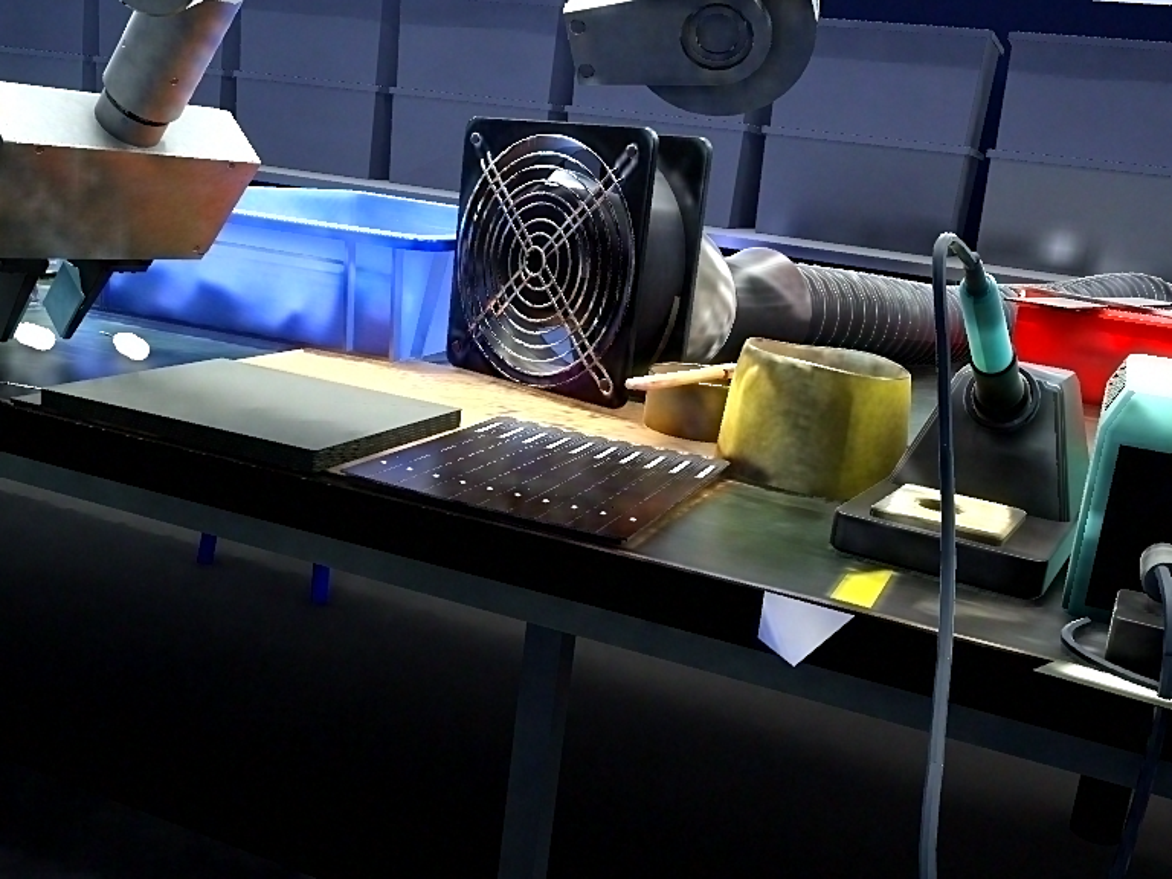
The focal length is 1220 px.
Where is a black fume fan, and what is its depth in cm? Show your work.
Position in the image: (591, 316)
Edges: (557, 394), (591, 123)
Apparent span = √((591 − 557)² + (394 − 123)²) = 273 px
Real span ≈ 16.3 cm
Depth = focal length × real span ÷ apparent span = 1220 × 16.3 ÷ 273 = 72.8 cm
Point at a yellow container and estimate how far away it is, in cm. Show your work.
Position in the image: (820, 429)
Edges: (726, 401), (907, 437)
Apparent span = √((907 − 726)² + (437 − 401)²) = 185 px
Real span ≈ 9.3 cm
Depth = focal length × real span ÷ apparent span = 1220 × 9.3 ÷ 185 = 61.3 cm
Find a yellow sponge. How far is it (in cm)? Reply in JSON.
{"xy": [975, 511], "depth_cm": 52.1}
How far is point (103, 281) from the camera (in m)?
0.723
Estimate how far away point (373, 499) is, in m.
0.524
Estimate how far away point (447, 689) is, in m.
2.042
